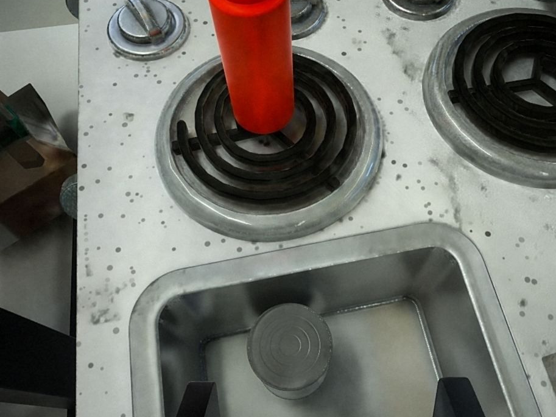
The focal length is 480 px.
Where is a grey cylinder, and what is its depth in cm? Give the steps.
Pixel: (297, 333)
Edges: (258, 317), (323, 381)
Size in pixels = sqrt((323 - 258)**2 + (381 - 317)**2) = 91 px
Real size ~ 5.1 cm
Distance from the camera = focal length * real size / size in pixels = 480 * 5.1 / 91 = 26.9 cm
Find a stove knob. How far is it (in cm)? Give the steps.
Pixel: (142, 28)
Edges: (118, 13), (170, 29)
Size in pixels = sqrt((170 - 118)**2 + (29 - 13)**2) = 54 px
Real size ~ 3.5 cm
Distance from the camera = focal length * real size / size in pixels = 480 * 3.5 / 54 = 31.1 cm
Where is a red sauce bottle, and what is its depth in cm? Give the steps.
Pixel: (254, 84)
Edges: (220, 54), (292, 51)
Size in pixels = sqrt((292 - 220)**2 + (54 - 51)**2) = 72 px
Real size ~ 3.3 cm
Distance from the camera = focal length * real size / size in pixels = 480 * 3.3 / 72 = 22.0 cm
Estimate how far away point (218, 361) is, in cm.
29.9
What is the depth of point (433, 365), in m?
0.299
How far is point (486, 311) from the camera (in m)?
0.246
